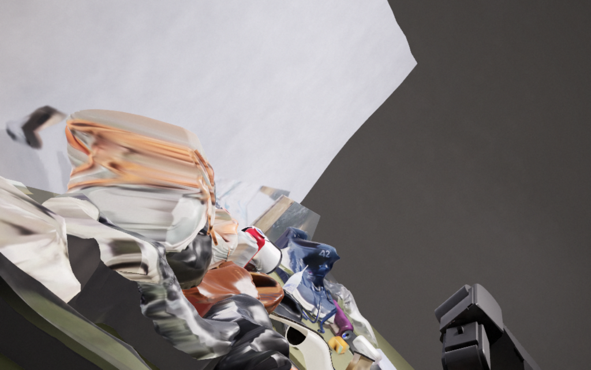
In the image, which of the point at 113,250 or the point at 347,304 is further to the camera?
the point at 347,304

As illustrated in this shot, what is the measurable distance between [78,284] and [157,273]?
0.465 ft

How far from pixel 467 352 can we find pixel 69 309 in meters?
0.784

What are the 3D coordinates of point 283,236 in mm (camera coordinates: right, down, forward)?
(-33, 139, 2201)

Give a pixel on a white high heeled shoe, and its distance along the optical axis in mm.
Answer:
[306,344], 1521 mm

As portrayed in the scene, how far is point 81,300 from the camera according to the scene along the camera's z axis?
1023 mm

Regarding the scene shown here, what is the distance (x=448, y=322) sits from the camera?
62.68 inches

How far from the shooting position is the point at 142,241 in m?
1.055

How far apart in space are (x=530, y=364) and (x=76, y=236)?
1.014 m

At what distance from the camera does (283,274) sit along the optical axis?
6.942 ft

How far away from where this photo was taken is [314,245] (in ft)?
6.864

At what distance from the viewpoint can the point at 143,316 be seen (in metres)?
1.067

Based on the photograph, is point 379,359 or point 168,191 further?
point 379,359

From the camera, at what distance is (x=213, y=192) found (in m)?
1.263

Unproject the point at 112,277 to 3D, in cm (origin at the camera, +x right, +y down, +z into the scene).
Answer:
(-23.3, 11.7, 104.4)

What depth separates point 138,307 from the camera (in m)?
1.071

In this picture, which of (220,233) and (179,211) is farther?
(220,233)

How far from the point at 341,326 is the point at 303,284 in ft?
0.466
